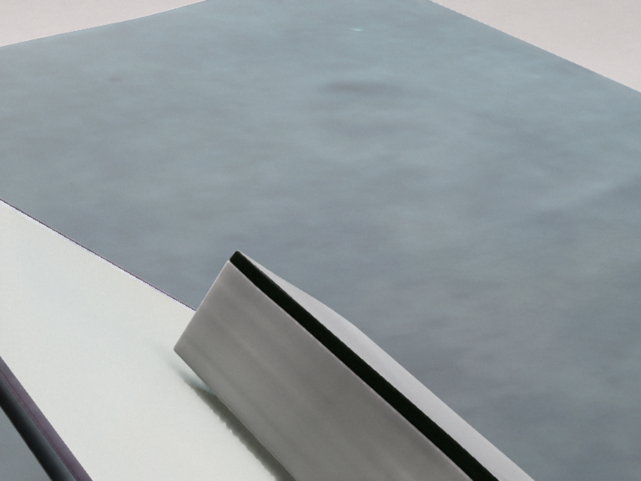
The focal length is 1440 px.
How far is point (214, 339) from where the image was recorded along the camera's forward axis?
33.2 centimetres

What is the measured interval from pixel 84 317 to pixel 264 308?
41 mm

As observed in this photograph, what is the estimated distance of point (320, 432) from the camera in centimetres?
29.7

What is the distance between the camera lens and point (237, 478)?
0.28 m

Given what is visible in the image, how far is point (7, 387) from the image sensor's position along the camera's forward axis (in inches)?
9.12

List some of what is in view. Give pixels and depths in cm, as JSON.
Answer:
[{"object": "rectangular block", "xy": [248, 337], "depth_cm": 32.4}]

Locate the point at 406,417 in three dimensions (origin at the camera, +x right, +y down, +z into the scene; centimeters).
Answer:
(1.7, 3.5, 28.4)

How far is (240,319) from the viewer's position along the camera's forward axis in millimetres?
328

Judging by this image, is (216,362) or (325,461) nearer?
(325,461)

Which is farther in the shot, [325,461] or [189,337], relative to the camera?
[189,337]

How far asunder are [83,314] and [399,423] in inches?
3.30

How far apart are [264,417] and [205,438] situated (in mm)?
21

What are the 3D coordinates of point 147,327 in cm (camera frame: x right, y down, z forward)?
(-4.4, 2.2, 36.5)

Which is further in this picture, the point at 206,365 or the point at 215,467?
the point at 206,365

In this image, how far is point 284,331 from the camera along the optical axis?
317 millimetres

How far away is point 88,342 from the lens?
303 mm

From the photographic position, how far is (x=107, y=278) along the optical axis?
0.39m
